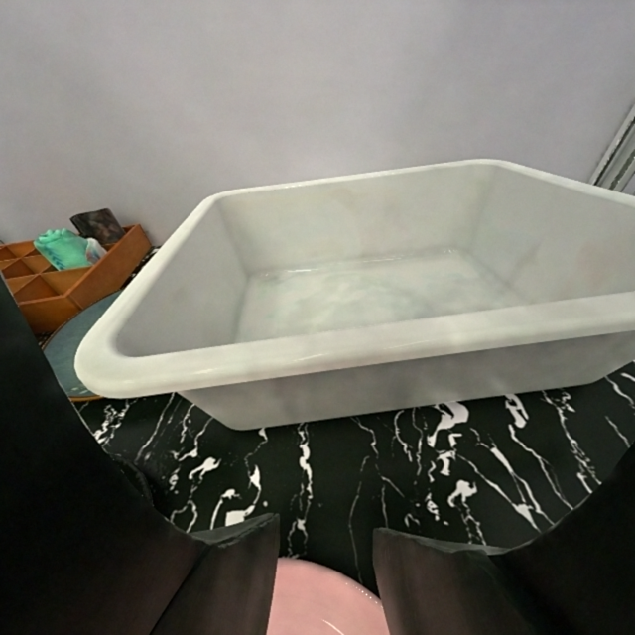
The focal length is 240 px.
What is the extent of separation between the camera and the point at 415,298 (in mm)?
321

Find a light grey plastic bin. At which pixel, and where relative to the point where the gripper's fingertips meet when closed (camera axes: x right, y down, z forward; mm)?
(444,240), offset (198, -196, 299)

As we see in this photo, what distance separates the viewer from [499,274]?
31.8cm

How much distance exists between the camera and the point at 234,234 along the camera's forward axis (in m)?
0.345

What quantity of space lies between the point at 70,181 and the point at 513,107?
76.6 centimetres

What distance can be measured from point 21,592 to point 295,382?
138 millimetres

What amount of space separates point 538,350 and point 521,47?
424 millimetres

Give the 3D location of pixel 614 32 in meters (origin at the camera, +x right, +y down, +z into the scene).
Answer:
(0.369, -0.354, 0.303)

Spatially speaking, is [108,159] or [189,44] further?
[108,159]

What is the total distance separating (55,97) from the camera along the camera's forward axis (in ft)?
1.257

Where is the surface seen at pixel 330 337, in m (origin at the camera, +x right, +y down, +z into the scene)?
(0.006, 0.009, 0.113)

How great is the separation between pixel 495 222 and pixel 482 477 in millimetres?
302

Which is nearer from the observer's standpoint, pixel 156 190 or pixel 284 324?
pixel 284 324

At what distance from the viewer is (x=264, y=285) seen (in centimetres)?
37.8

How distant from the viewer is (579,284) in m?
0.227

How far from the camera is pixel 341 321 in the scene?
0.300 m

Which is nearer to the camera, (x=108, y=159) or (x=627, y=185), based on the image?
(x=627, y=185)

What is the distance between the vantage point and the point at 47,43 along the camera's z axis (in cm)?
34.3
